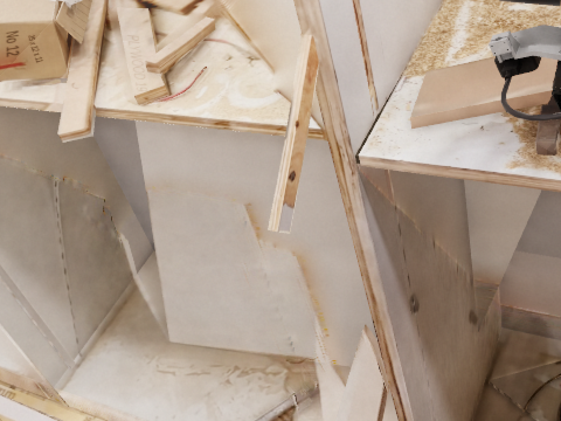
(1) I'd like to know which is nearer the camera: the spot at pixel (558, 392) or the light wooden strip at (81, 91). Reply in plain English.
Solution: It looks like the light wooden strip at (81, 91) is nearer.
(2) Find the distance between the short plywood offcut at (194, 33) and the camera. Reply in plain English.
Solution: 44.9 inches, roughly.
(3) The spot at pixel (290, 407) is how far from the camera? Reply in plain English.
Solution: The camera is 78.8 inches from the spot at pixel (290, 407).
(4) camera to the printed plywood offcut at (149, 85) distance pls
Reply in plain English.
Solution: Around 42.1 inches.
